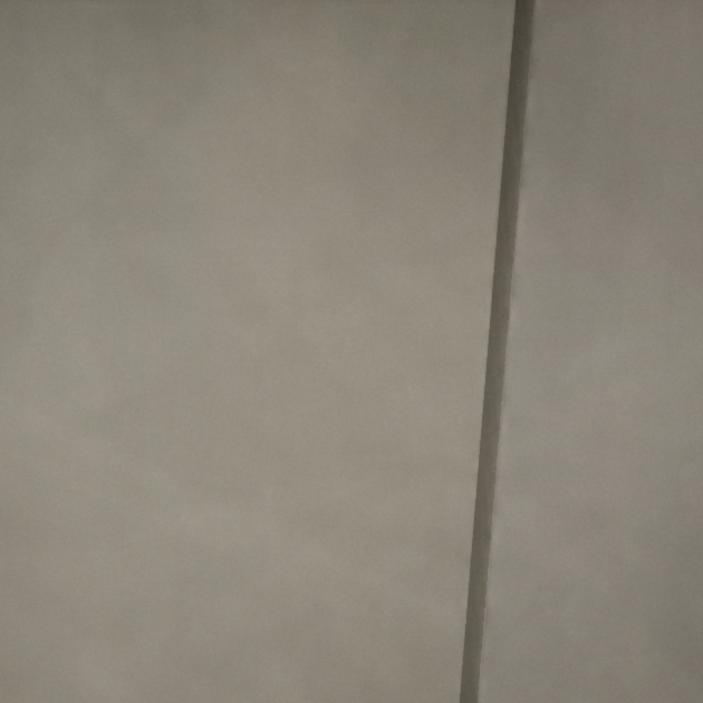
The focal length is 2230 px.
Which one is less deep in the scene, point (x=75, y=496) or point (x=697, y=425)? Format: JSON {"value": "point (x=75, y=496)"}
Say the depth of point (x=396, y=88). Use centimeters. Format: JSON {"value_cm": 47.1}
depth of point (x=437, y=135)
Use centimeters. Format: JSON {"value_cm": 48.1}
